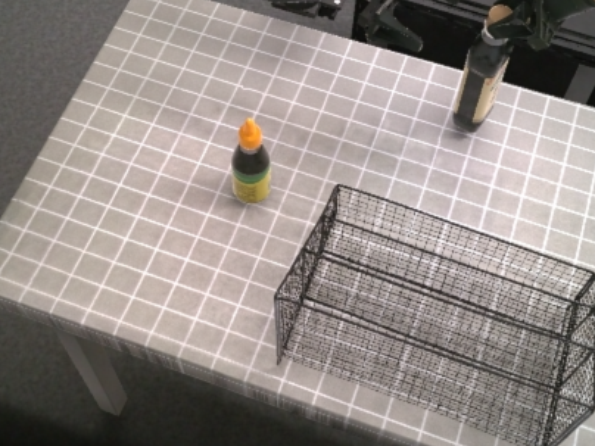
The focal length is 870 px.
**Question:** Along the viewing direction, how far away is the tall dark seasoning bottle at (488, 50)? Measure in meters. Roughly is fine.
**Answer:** Approximately 1.2 metres.

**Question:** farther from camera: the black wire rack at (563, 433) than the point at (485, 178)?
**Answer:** No

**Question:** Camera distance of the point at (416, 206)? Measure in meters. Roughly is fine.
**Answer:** It's roughly 1.3 metres from the lens.

